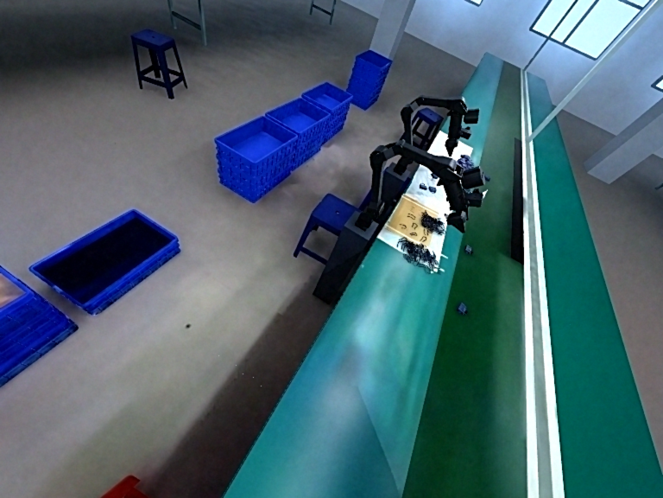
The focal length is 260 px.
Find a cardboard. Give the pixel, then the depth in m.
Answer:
(396, 217), 1.372 m

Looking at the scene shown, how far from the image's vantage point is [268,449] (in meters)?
0.674

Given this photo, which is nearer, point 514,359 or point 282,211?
point 514,359

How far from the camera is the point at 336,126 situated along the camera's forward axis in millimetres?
3042

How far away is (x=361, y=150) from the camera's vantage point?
10.265 ft

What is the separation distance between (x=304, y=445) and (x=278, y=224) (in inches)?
64.21

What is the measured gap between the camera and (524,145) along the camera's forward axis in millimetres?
2552

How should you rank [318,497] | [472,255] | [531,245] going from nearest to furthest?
[318,497]
[472,255]
[531,245]

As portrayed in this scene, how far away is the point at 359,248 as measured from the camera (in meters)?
1.286

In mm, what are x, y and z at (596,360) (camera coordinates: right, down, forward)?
(1196, 502, 1155)

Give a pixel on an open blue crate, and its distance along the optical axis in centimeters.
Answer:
[128, 265], 151.3 centimeters

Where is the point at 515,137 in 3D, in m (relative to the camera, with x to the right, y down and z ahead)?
(1.899, -1.143, 2.633)

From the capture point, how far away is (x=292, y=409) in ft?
2.429

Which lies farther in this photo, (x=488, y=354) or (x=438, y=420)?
(x=488, y=354)

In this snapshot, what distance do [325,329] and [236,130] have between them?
1831mm

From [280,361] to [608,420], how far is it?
146.6 centimetres

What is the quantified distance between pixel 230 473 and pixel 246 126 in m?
2.262

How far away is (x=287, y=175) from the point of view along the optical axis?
97.66 inches

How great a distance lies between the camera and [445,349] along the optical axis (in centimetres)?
98.6
